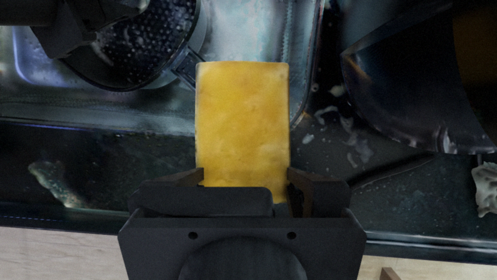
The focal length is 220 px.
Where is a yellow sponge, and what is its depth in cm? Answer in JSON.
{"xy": [245, 149], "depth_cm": 17.7}
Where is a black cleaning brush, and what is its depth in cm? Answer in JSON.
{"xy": [359, 184], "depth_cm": 26.6}
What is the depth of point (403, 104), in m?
0.224
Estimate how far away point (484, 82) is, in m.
0.087
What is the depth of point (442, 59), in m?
0.217
